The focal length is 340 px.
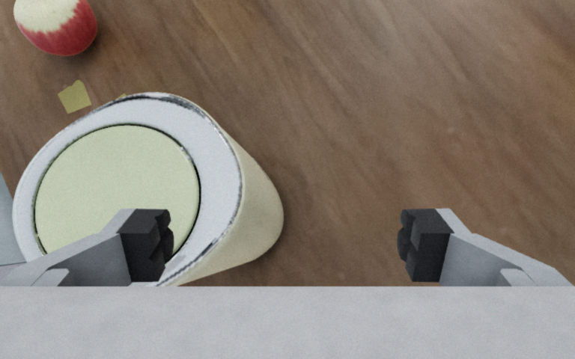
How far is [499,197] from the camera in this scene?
0.299m

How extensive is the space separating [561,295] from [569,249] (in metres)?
0.288

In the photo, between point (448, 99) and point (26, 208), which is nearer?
point (26, 208)

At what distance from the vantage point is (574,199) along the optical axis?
28.7 cm

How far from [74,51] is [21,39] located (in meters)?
0.115

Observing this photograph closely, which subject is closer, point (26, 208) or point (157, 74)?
point (26, 208)

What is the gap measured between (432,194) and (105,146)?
0.264 metres

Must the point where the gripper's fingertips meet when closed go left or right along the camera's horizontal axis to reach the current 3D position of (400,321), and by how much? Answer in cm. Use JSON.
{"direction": "right", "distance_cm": 1.9}

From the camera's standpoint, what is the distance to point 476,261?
0.092m

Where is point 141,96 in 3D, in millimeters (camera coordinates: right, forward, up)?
(-92, 216, 52)

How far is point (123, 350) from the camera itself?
0.052 m

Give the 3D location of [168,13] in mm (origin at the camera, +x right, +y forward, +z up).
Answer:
(-134, 389, 188)

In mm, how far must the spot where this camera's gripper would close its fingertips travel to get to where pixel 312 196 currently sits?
215

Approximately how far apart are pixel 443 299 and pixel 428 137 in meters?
0.280

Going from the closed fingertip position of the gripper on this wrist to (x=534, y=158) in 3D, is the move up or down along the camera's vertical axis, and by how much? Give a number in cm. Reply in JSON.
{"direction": "up", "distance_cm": 3.4}

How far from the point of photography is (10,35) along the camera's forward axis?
0.433 m

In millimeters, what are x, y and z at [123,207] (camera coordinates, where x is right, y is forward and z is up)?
(-94, 197, -16)

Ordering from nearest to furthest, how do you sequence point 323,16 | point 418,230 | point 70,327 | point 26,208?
point 70,327, point 418,230, point 26,208, point 323,16

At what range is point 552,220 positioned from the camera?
28.9cm

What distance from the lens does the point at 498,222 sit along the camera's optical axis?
11.68 inches

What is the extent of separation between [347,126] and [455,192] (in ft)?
0.374

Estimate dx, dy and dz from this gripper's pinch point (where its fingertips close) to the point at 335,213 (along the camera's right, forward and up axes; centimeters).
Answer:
(4.6, 20.8, -1.7)

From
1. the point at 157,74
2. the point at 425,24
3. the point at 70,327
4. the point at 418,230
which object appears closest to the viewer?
the point at 70,327

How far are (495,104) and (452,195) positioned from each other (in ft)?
0.296

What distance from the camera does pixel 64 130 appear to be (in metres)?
0.209

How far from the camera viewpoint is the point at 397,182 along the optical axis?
1.042ft

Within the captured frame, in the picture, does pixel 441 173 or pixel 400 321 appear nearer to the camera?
pixel 400 321
